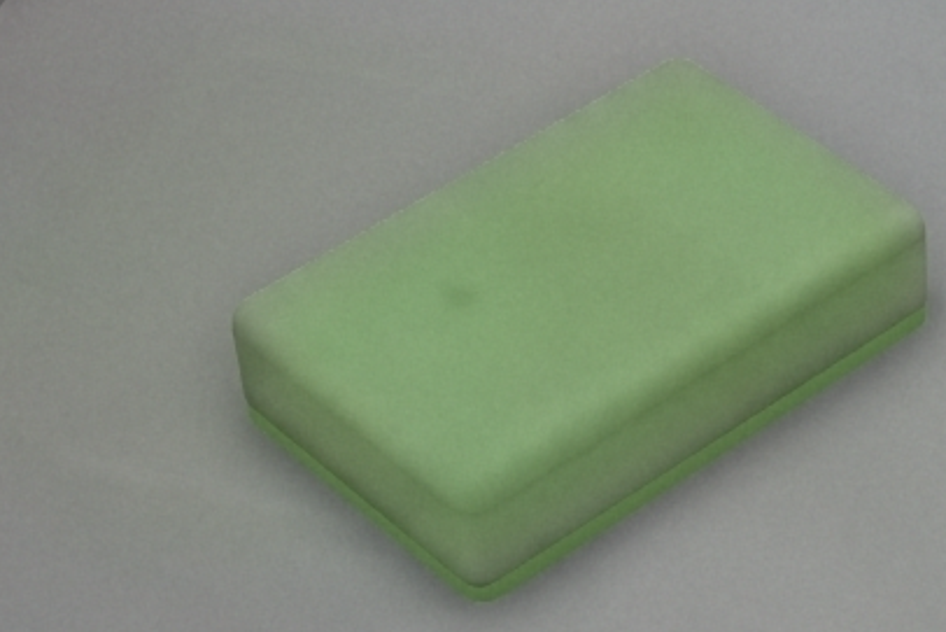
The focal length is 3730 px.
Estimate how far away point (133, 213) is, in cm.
71.2
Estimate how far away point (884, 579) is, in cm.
62.9
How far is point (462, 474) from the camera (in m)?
0.616
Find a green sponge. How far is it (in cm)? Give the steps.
Pixel: (572, 339)
Endpoints: (323, 480), (831, 153)
Size in the image = √((831 - 323)² + (480 - 153)²) = 604 px
Physical size ≈ 10.9 cm
Depth = focal length × physical size / size in the image = 3730 × 10.9 / 604 = 67.3 cm
